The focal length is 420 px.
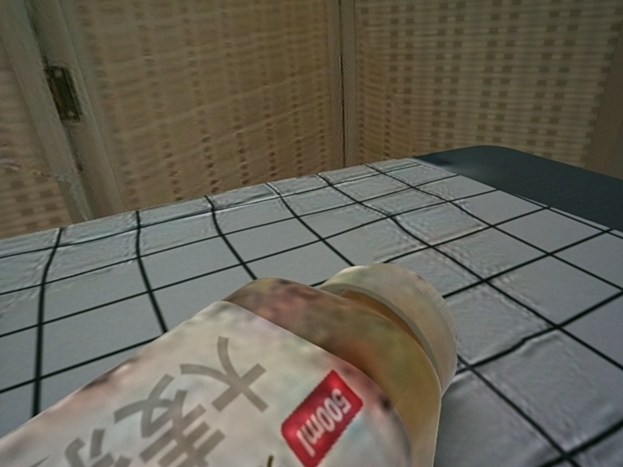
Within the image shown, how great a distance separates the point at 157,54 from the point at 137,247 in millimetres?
352

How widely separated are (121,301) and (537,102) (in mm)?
615

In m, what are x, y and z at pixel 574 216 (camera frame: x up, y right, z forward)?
(0.010, 0.163, 0.259)

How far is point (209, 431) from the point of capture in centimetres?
6.7

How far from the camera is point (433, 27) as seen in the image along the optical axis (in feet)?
2.05

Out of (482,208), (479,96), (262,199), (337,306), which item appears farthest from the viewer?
(479,96)

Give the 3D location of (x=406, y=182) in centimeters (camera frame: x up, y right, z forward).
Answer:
(4.0, 7.4, 32.6)

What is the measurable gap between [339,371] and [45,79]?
1.631 feet

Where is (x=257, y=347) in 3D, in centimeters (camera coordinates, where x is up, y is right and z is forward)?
(-2.3, -1.1, 8.4)

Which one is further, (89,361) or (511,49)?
(511,49)

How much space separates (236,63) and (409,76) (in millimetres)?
275

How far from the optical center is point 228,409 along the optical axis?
0.07m

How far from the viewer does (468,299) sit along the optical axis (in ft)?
0.63

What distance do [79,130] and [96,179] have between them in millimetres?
60

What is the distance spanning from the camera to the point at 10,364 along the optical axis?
0.17 m

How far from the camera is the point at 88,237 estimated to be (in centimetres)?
26.7

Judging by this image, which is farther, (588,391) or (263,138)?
(263,138)

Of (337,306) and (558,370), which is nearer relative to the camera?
(337,306)

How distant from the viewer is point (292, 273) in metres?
0.22

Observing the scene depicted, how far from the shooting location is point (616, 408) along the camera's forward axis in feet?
0.45

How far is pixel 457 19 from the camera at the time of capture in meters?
0.61

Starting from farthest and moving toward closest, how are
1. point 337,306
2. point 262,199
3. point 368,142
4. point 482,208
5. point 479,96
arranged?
point 368,142 → point 479,96 → point 262,199 → point 482,208 → point 337,306
